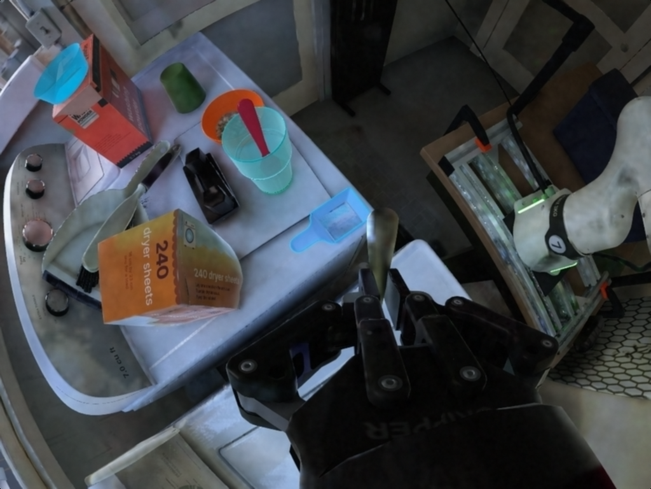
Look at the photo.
From this vantage point, how far off is pixel <532, 95>? (Unit: cm) Answer in JSON.
Answer: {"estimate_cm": 48.2}
Please estimate how far the blue scoop seen at <344, 221> lies from the hand brush seen at <115, 221>. (Unit: cm) Answer in JSON.
Answer: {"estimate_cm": 38.8}
how far away is the blue scoop seen at <344, 221> from the camera in this shot
(Unit: cm) Answer in JSON.
Answer: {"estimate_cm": 45.1}
So how far away from us is the hand brush seen at <115, 221> in this picture? (Unit: cm) Answer in JSON.
Answer: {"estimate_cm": 37.4}
What's the depth of the tall black panel seen at <361, 22> in this frame? (Unit: cm) Answer in JSON.
Answer: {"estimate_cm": 98.9}
